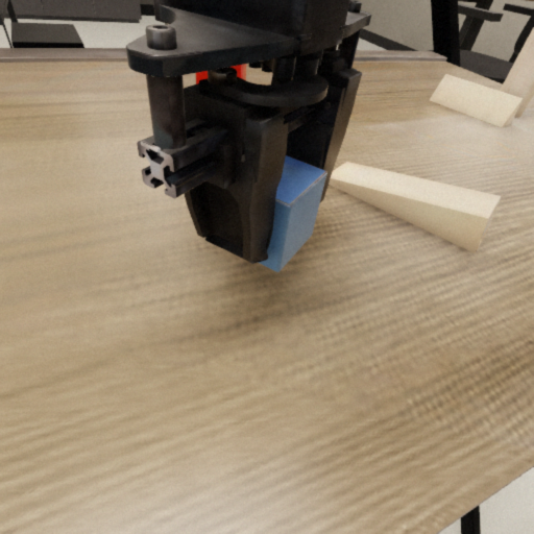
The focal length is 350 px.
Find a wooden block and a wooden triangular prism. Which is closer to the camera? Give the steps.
Wooden block: pixel (465, 223), depth ≈ 17.1 cm
Wooden triangular prism: pixel (478, 102), depth ≈ 32.7 cm
Depths: 17.1 < 32.7
Answer: wooden block
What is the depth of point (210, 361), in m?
0.117
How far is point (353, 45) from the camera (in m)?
0.125
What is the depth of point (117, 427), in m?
0.099
